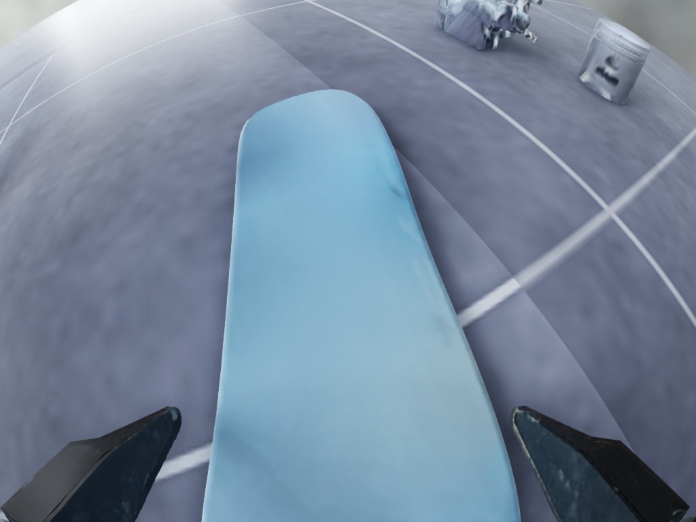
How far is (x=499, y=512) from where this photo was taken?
0.233 feet

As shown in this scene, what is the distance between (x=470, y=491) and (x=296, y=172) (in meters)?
0.13

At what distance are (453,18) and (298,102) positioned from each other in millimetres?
212

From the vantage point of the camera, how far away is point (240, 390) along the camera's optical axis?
91 mm

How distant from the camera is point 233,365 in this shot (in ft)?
0.31

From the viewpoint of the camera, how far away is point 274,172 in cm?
14.0

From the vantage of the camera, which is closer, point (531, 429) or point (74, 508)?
point (74, 508)

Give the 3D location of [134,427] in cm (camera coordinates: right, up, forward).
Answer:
(-5.3, -4.1, 6.5)

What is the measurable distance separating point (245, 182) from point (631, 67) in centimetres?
33.4

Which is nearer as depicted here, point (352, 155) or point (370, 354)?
point (370, 354)

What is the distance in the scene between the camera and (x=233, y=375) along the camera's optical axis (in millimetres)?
94

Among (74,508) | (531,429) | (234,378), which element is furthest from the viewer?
(234,378)

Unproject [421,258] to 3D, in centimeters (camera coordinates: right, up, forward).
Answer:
(2.6, 0.1, 11.6)

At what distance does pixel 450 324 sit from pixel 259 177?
9.7 centimetres

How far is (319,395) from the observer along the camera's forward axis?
0.300 feet

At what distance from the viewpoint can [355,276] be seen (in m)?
0.11

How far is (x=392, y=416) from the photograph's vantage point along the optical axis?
0.09m
